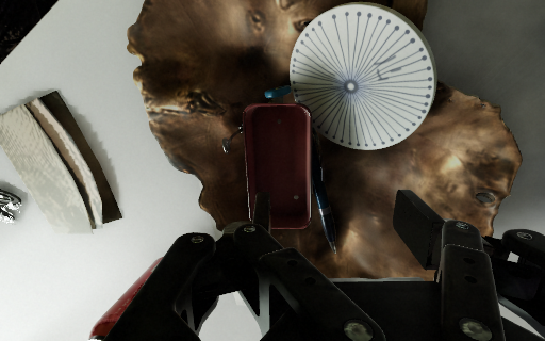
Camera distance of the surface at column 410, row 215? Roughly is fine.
Estimated at 15 centimeters.
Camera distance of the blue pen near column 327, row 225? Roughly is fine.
Estimated at 28 centimeters.
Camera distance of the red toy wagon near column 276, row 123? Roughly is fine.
Estimated at 25 centimeters.
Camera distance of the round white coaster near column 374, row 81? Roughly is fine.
Estimated at 21 centimeters.
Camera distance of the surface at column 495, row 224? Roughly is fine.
Estimated at 27 centimeters.
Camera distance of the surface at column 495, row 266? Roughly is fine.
Estimated at 11 centimeters.
